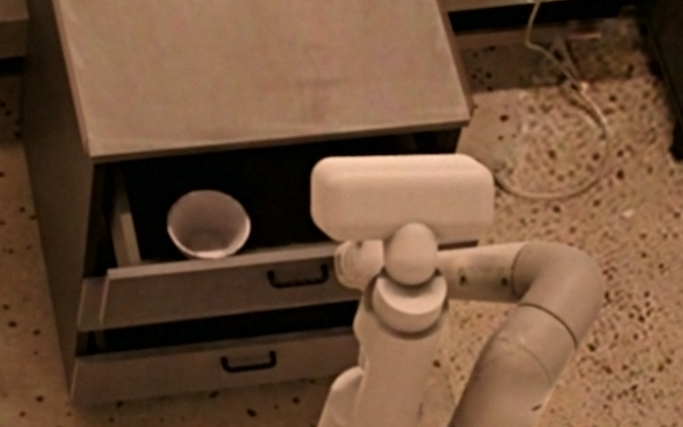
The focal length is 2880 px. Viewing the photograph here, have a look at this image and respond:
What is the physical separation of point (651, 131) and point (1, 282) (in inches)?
50.95

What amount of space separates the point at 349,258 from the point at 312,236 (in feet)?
1.107

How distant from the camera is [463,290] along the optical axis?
4.056 metres

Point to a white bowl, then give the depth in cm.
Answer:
(203, 216), 456.3 cm

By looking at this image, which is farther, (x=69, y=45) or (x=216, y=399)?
(x=216, y=399)

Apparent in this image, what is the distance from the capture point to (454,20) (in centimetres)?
545.0

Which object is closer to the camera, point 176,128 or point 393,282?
point 393,282

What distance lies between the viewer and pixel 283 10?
4.559 metres

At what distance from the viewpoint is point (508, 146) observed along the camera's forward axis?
5470 mm

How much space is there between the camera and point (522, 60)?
5.593 meters

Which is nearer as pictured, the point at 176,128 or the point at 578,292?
the point at 578,292

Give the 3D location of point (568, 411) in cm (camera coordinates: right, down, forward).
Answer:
(40.5, 35.3, 515.0)

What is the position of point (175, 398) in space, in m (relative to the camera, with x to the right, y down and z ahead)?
(-0.293, 0.326, 5.060)

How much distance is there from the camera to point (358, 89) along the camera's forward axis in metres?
4.489

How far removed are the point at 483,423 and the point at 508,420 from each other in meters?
0.045

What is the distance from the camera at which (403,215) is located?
3758mm

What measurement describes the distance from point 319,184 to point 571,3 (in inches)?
71.17

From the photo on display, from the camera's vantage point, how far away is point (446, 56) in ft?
14.921
